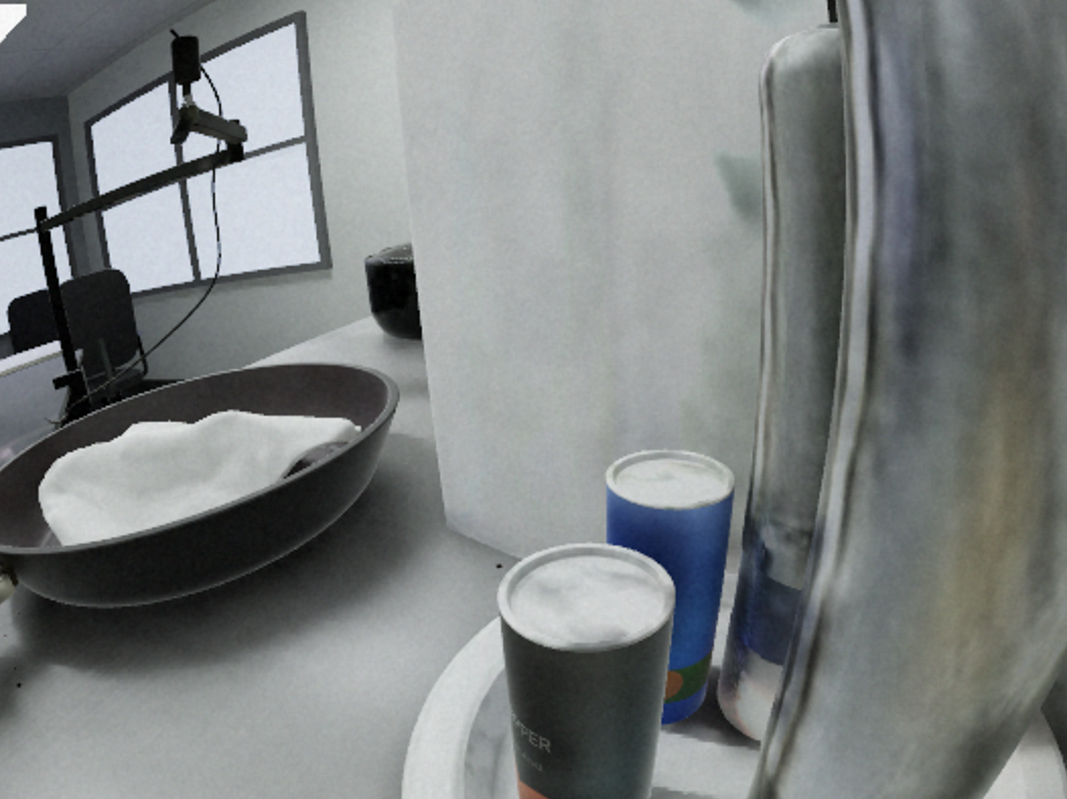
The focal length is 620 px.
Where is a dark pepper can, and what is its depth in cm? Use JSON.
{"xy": [593, 678], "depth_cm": 12.2}
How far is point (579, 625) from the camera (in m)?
0.129
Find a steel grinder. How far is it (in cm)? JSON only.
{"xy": [940, 465], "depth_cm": 5.8}
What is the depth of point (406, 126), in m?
0.250
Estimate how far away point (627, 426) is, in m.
0.250
